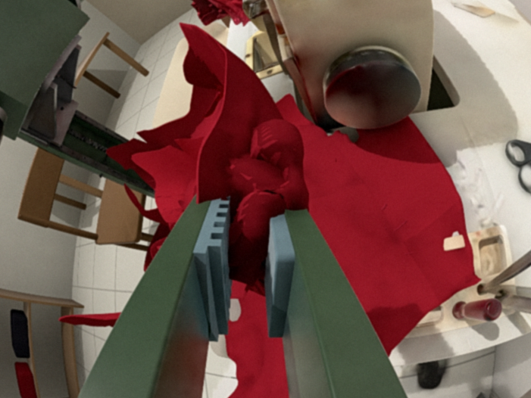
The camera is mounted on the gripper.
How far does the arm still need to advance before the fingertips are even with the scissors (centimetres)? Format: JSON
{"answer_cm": 2.6}
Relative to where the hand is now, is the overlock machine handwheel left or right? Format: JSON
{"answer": "right"}
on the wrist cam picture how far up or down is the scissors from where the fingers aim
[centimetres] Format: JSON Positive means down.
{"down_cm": -0.2}
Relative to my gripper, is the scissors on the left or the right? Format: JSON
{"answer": "right"}
